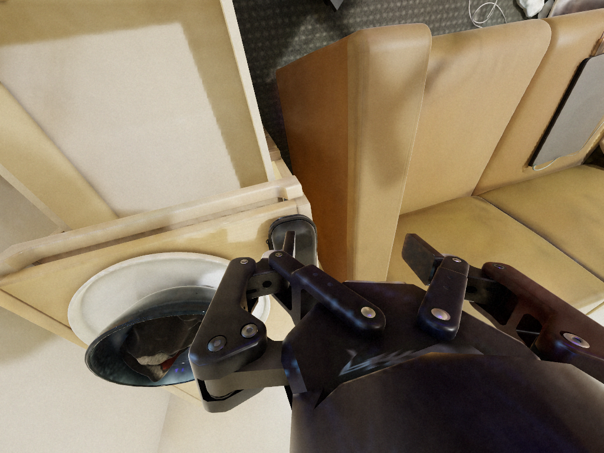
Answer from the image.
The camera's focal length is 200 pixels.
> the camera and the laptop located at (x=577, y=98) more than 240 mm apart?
yes
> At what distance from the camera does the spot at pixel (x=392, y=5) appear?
736 mm
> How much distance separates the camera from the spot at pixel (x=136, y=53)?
273 mm
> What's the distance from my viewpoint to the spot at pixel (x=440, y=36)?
467 mm
